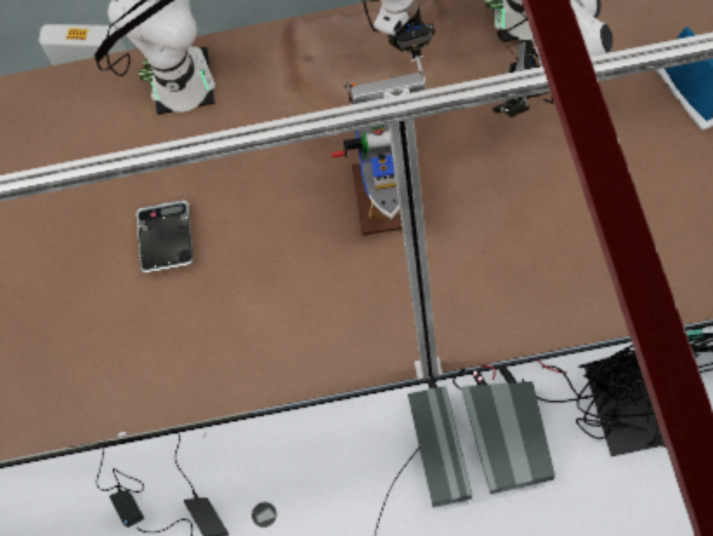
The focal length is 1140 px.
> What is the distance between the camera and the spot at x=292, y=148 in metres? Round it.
approx. 3.2 meters
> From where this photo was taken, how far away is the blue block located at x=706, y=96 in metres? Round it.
approx. 3.1 meters
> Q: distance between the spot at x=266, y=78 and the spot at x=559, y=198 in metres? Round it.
approx. 0.9 meters
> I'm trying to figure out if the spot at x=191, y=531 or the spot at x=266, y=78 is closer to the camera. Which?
the spot at x=191, y=531
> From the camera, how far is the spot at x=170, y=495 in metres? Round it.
approx. 2.8 meters
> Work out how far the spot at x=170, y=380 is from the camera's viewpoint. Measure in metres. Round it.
approx. 2.9 meters
